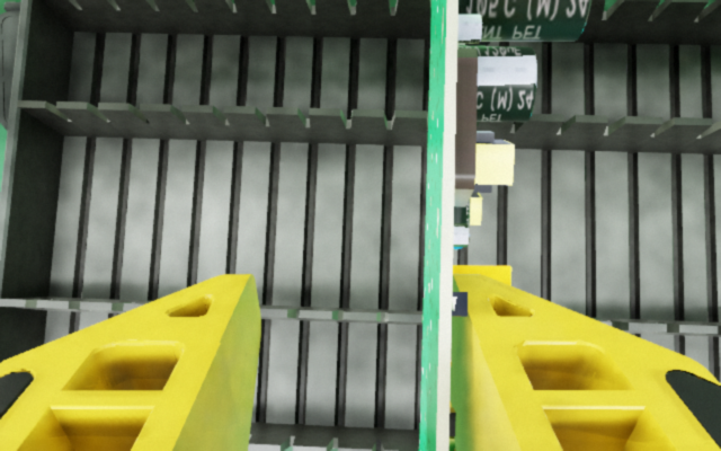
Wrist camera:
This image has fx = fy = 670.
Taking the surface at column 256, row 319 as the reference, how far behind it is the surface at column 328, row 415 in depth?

It's 11.1 cm deeper.

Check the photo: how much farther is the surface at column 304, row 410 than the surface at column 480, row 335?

By about 13.4 cm.

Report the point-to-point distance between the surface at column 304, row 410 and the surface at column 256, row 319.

The distance is about 12.1 cm.

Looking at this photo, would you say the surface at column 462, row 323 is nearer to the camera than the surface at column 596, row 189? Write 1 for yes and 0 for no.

1

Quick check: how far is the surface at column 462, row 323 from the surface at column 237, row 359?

3.2 cm or so.

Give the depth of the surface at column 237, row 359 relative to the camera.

About 9.4 cm.

